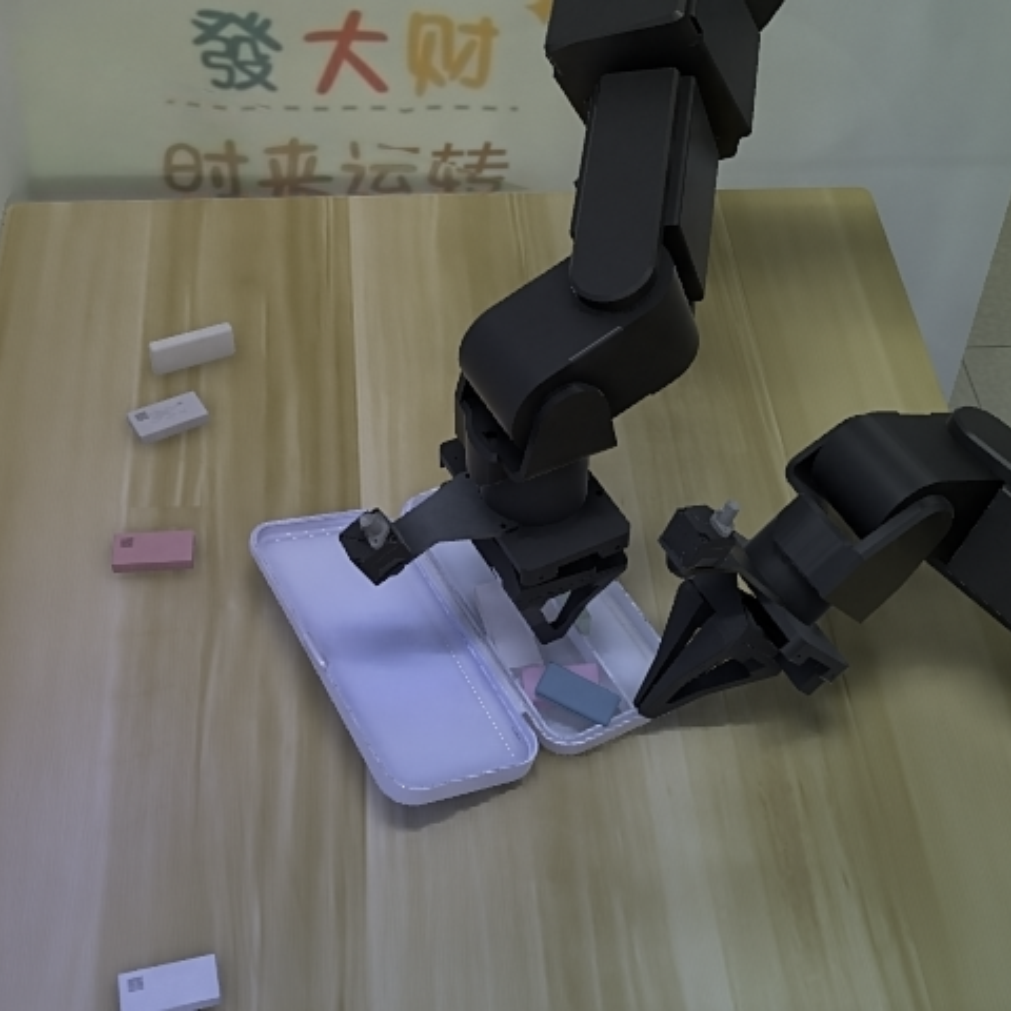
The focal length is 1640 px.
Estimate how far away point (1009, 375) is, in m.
2.275
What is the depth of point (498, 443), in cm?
82.1
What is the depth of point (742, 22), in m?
0.904
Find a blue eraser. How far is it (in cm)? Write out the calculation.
Position in the image: (565, 683)
Opposite edges: (541, 677), (613, 713)
Size in pixels = sqrt((613 - 541)**2 + (713 - 677)**2) = 80 px
Real size ~ 4.4 cm
Distance = focal length * real size / size in pixels = 1640 * 4.4 / 80 = 90.2 cm
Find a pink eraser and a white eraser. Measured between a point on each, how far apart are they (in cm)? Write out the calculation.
Pink eraser: pixel (167, 548), depth ~ 94.7 cm
White eraser: pixel (154, 424), depth ~ 101.0 cm
Gap in the image plane ~ 8.0 cm
Depth gap = 101.0 - 94.7 = 6.3 cm
Total distance = sqrt(gap in the image plane**2 + depth gap**2) = sqrt(8.0**2 + 6.3**2) = 10.2 cm
